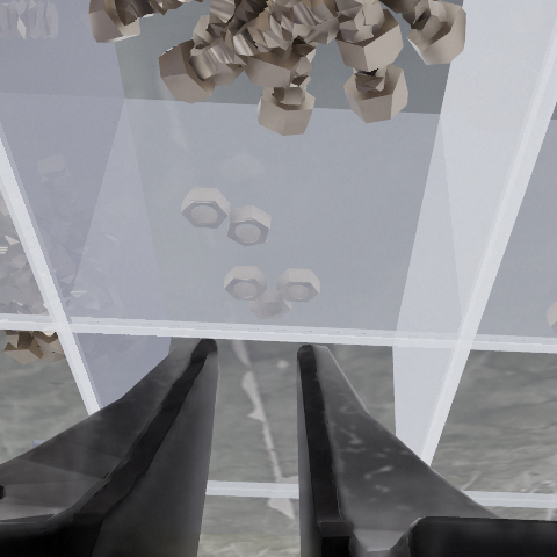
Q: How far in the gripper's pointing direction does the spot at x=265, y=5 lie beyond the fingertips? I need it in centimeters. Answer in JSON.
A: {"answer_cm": 0.5}
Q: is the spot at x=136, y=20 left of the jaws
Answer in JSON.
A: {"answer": true}
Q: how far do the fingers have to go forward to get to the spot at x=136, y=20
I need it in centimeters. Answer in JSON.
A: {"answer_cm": 0.7}
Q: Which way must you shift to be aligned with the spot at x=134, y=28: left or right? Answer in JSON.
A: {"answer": "left"}
